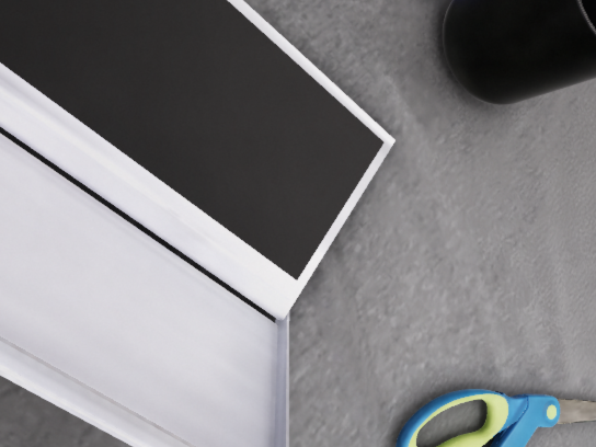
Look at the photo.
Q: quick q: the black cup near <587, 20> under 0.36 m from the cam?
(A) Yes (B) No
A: (A)
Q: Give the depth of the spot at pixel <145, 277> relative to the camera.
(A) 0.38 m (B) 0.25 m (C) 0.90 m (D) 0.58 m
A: (B)
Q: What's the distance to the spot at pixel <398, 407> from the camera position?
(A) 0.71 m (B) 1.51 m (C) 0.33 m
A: (C)
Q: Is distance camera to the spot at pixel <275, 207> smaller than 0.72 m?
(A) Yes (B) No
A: (A)
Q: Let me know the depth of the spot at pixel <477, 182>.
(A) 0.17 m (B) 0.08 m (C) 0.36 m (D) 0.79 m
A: (C)
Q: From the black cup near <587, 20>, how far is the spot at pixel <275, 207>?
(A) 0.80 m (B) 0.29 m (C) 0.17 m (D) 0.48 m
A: (C)
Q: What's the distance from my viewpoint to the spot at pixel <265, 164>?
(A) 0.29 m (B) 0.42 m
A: (A)
